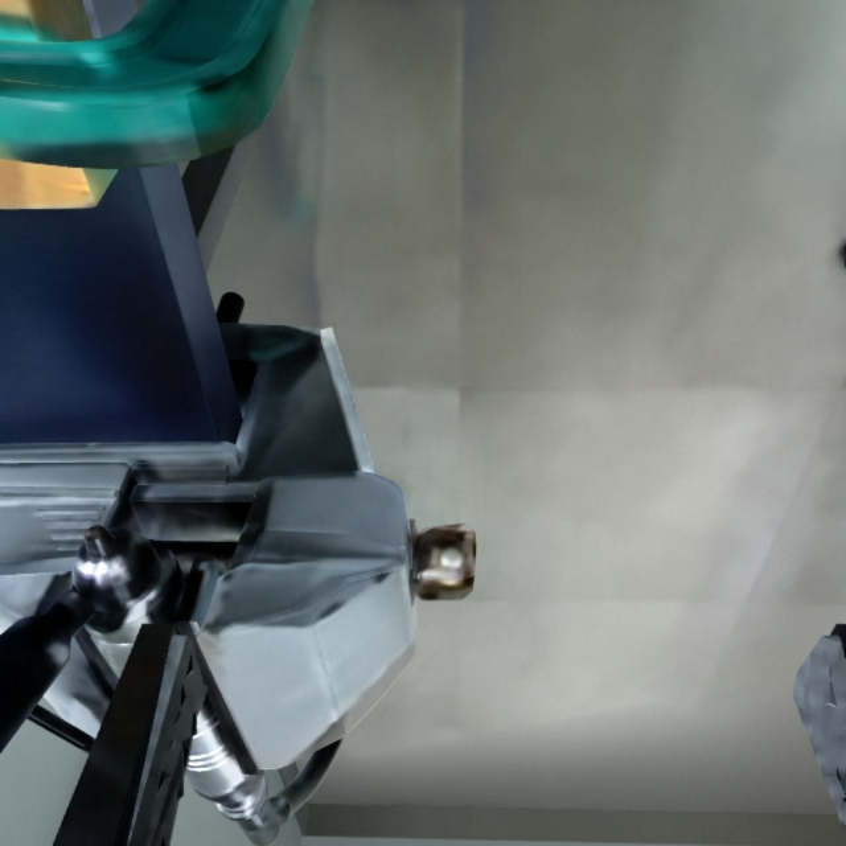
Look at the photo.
What's the distance between the gripper's fingertips and point (53, 430)?
Answer:
7.4 inches
What's the distance between the gripper's fingertips and point (127, 179)?
Answer:
5.6 inches
What's the distance between the gripper's fingertips and point (225, 188)?
Answer:
16.5 inches
